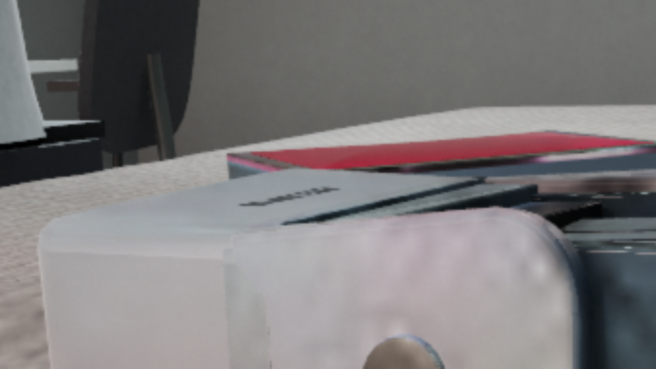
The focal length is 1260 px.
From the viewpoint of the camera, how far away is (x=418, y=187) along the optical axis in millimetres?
177

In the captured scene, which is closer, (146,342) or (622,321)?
(622,321)

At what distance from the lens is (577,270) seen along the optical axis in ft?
0.404

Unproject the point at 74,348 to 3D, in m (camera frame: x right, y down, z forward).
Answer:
(-0.032, 0.021, 0.160)

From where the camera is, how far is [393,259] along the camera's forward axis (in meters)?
0.133

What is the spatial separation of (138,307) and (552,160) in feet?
0.756

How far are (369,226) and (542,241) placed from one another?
0.020 m

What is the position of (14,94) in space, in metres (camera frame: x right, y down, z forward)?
(-0.158, -0.045, 0.629)

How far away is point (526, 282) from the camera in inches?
4.91

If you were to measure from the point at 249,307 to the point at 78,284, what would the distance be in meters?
0.027

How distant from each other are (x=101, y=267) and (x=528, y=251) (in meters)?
0.057

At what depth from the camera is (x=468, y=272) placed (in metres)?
0.128

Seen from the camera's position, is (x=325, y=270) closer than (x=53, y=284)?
Yes

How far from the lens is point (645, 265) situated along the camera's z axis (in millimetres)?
121

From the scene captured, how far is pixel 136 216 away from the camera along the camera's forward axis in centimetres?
16.0

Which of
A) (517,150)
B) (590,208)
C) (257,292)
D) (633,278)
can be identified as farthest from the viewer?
(517,150)

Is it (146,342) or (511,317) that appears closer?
(511,317)

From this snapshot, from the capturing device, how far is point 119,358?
156 mm

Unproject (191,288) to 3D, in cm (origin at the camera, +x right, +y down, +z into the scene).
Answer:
(-1.6, 1.2, 14.8)

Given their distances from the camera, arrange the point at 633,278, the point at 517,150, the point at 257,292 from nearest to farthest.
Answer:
the point at 633,278, the point at 257,292, the point at 517,150

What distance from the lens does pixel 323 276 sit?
13.8 cm

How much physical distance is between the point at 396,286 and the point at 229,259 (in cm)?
2.2

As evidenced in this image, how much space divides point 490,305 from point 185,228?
4.1 cm
